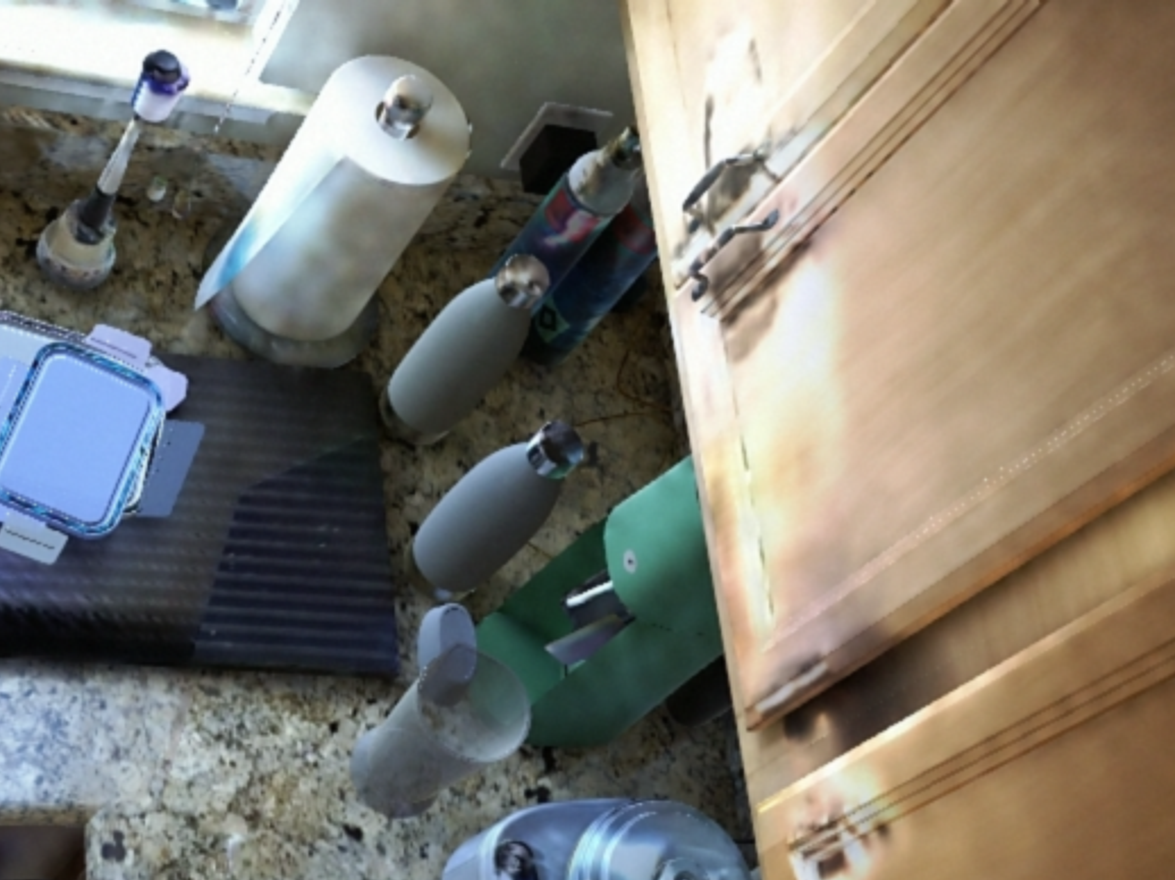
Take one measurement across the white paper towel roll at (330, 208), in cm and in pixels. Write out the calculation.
Real size: about 14.0 cm
Opposite edges: (272, 177), (406, 249)
Size in the image = sqrt((406 - 272)^2 + (249 - 177)^2) = 152 px
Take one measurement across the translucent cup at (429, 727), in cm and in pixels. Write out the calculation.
Real size: about 8.8 cm
Opposite edges: (401, 699), (474, 773)
Size in the image = sqrt((474 - 401)^2 + (773 - 699)^2) = 104 px
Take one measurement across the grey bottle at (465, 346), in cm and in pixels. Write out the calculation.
Real size: about 8.2 cm
Opposite edges: (433, 320), (501, 376)
Size in the image = sqrt((501 - 433)^2 + (376 - 320)^2) = 88 px
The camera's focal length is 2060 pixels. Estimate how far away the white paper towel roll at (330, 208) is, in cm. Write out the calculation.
Depth = focal length * real size / size in the image = 2060 * 14.0 / 152 = 189.7 cm
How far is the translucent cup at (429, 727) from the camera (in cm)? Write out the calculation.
Depth = focal length * real size / size in the image = 2060 * 8.8 / 104 = 174.3 cm
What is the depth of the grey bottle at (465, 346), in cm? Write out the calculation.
Depth = focal length * real size / size in the image = 2060 * 8.2 / 88 = 192.0 cm
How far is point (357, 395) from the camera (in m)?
2.019
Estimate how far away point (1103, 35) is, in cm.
115.3
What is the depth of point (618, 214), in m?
1.951
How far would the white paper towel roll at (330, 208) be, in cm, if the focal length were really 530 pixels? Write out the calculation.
Depth = focal length * real size / size in the image = 530 * 14.0 / 152 = 48.8 cm
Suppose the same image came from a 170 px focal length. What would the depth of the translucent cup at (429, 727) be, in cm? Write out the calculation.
Depth = focal length * real size / size in the image = 170 * 8.8 / 104 = 14.4 cm
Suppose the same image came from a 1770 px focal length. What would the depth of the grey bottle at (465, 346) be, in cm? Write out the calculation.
Depth = focal length * real size / size in the image = 1770 * 8.2 / 88 = 164.9 cm
